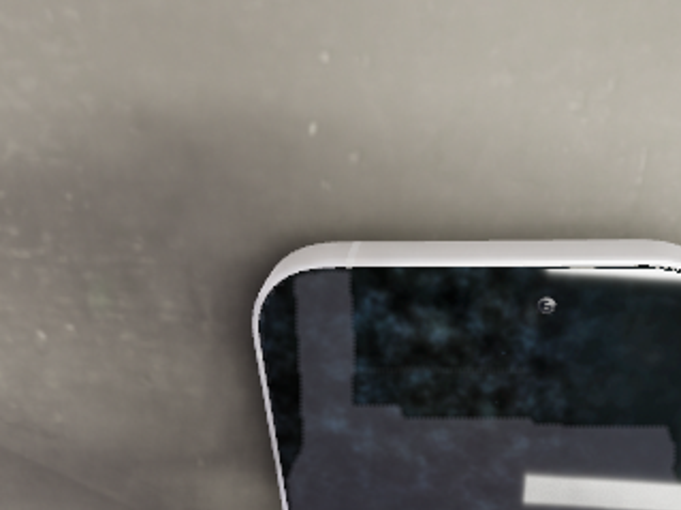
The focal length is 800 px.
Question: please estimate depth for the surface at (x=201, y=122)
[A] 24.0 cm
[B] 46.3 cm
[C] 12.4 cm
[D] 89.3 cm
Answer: C

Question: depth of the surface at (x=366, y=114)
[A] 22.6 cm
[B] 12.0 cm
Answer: B

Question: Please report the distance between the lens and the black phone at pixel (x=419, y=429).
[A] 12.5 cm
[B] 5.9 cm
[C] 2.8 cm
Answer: A

